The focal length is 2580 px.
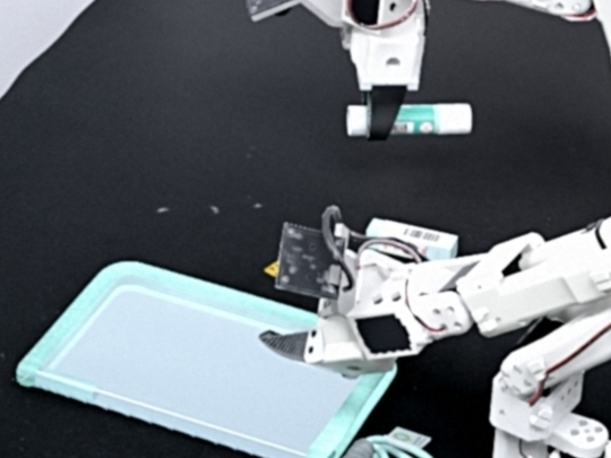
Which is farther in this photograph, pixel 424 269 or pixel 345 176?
pixel 345 176

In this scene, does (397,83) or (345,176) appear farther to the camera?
(345,176)

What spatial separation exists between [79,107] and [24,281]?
0.679 feet

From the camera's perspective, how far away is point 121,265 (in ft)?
5.55

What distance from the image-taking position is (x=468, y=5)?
199.4 cm

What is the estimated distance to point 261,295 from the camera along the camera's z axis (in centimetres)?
169.3

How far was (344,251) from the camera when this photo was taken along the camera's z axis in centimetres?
144.0

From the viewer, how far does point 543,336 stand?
1426 mm

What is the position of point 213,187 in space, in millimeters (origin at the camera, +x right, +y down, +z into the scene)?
(-64, -29, 1792)

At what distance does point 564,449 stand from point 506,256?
121 millimetres

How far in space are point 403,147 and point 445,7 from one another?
197 millimetres

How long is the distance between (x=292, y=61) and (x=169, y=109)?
11.1cm

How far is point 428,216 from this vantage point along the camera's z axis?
5.795 feet

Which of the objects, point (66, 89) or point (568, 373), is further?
point (66, 89)

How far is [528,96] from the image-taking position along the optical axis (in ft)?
6.20

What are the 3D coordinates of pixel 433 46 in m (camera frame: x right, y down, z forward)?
(0.097, -0.137, 1.944)

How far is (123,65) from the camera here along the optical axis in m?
1.92
